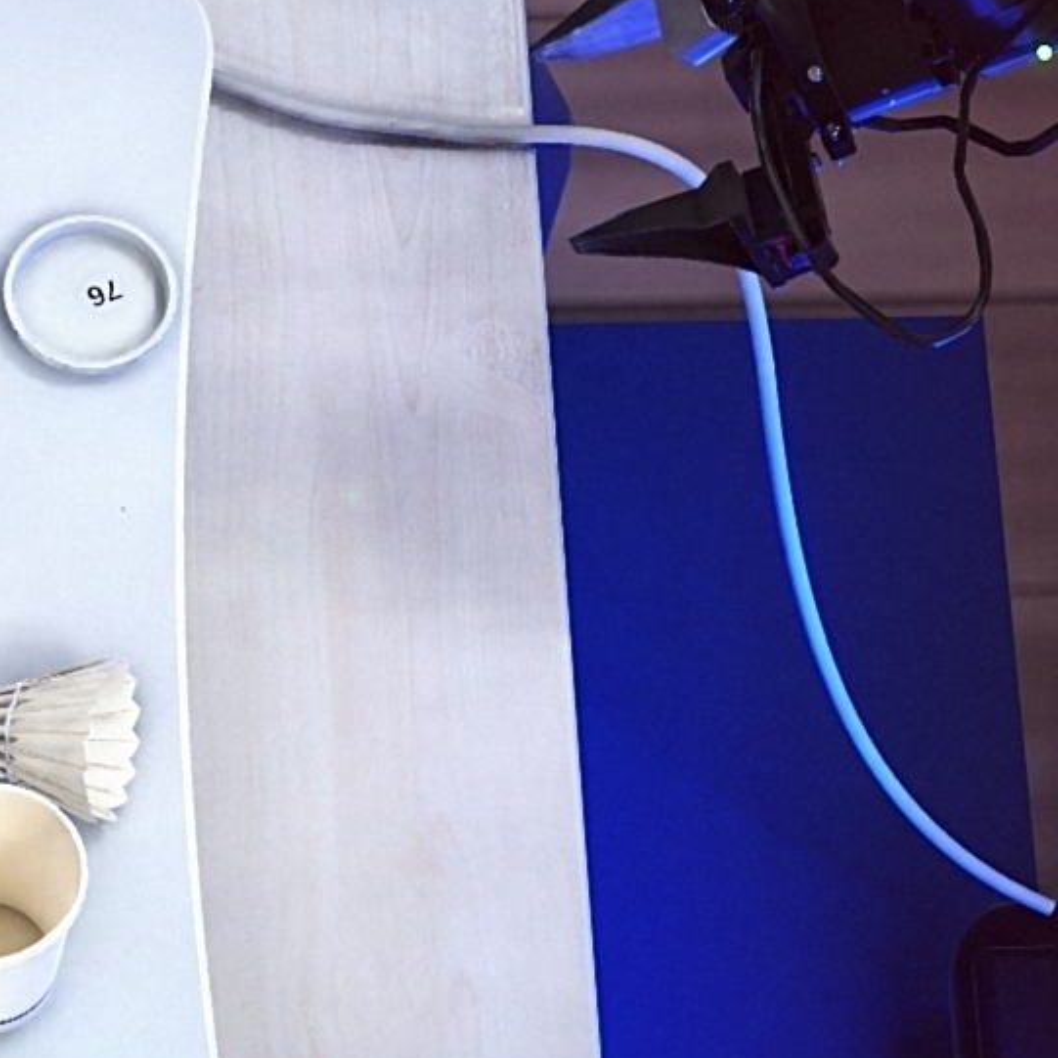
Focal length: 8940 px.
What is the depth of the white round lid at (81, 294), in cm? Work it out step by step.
Actual span ≈ 6.7 cm
Edge pixels: (4, 294), (177, 294)
Span in the image = 177 − 4 = 173 px
Distance = focal length × actual span / span in the image = 8940 × 6.7 / 173 = 346.2 cm
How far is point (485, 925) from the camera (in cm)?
340.1
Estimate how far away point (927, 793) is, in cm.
425.1
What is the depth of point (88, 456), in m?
3.425
